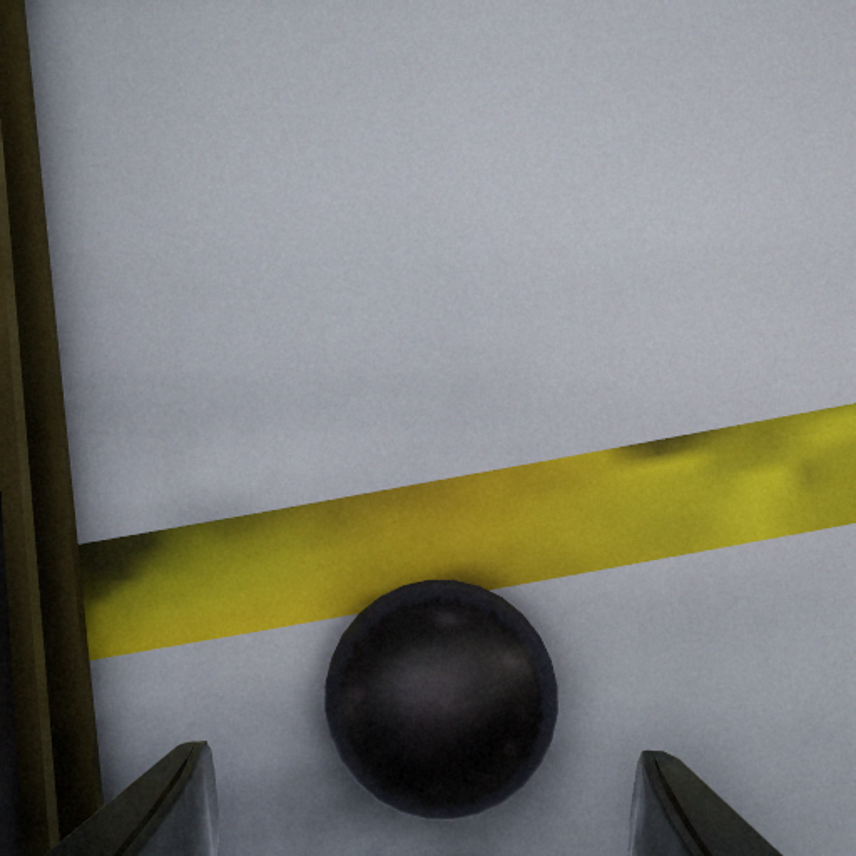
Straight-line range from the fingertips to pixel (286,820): 3 centimeters.
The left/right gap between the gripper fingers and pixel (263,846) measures 2 centimeters to the left.
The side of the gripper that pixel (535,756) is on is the right.
